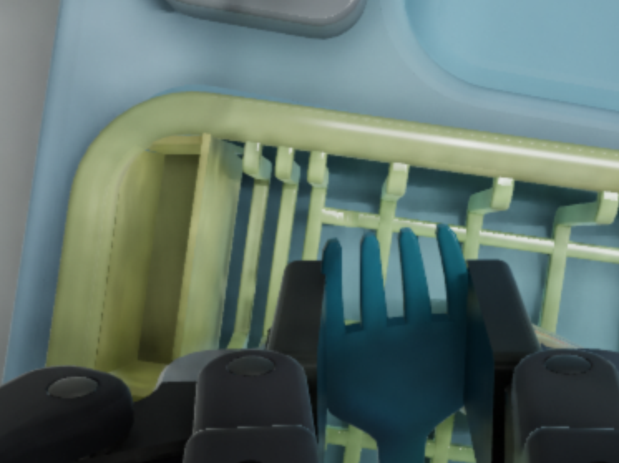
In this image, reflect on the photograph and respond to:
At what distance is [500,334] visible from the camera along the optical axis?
144mm

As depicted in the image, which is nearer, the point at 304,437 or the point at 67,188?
the point at 304,437

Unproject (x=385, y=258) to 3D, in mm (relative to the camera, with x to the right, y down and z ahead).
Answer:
(21, 7, 334)

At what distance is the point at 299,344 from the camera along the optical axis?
0.142 m

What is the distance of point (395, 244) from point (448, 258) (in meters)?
0.174

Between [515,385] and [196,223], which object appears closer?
[515,385]

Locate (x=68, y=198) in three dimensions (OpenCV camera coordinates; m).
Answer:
(-0.057, -0.008, 0.286)

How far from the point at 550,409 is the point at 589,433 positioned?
1.3cm

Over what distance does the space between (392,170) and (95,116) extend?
0.072m

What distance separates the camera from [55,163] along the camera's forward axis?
28.6cm

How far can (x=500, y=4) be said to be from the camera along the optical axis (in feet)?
1.118

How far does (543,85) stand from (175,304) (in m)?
0.121

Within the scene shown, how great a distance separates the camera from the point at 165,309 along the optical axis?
0.325 metres

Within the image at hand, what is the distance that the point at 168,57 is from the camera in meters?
0.284

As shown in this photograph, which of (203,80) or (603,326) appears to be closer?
(203,80)

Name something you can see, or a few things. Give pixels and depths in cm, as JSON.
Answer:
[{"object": "blue toy fork", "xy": [404, 382], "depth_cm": 17.4}, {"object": "yellow toy plate rack", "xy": [158, 291], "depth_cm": 32.5}]

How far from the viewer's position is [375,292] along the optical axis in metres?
0.168

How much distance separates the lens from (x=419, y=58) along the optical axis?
0.282m
